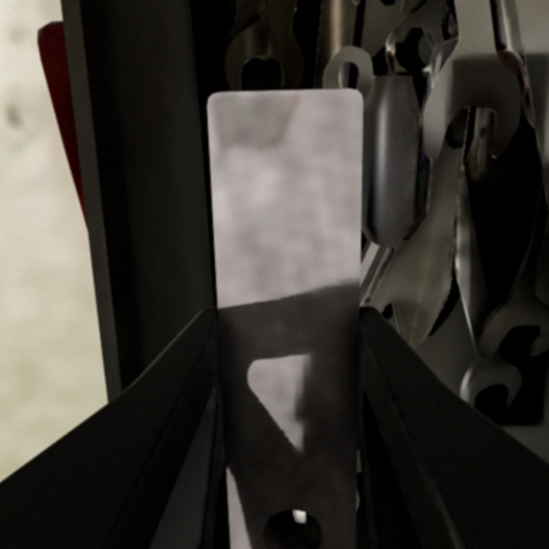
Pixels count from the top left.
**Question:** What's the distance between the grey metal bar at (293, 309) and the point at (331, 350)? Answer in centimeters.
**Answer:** 1.0

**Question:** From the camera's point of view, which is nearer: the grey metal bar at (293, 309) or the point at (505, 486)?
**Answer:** point at (505, 486)

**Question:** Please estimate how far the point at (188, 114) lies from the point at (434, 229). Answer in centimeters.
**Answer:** 9.4

